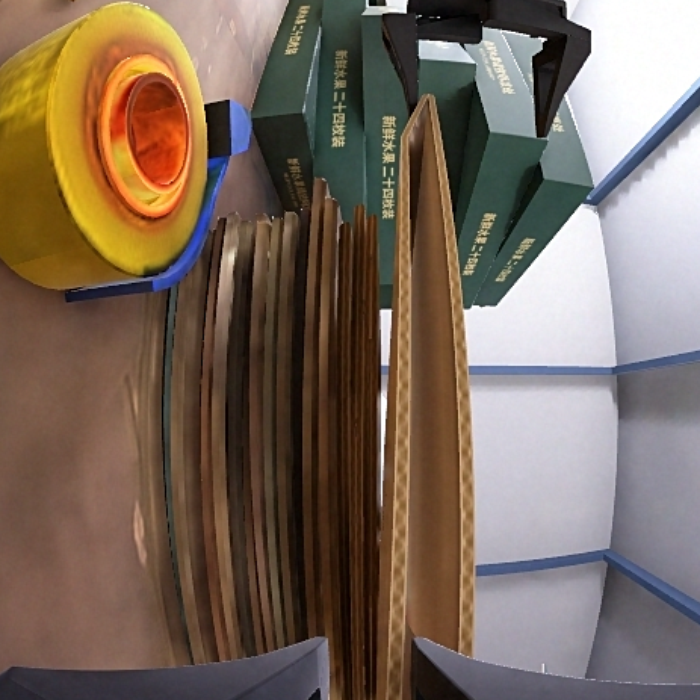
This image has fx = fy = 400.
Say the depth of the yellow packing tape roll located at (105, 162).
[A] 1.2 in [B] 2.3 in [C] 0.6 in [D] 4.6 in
D
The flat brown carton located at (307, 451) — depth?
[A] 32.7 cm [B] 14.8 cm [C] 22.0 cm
C
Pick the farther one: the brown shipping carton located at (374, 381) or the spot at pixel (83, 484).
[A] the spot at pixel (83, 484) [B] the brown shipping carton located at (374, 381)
B
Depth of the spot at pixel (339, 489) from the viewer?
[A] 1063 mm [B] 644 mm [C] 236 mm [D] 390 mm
C
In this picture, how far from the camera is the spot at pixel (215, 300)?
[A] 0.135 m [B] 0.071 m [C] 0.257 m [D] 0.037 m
C
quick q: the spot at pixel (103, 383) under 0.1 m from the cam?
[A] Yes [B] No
B
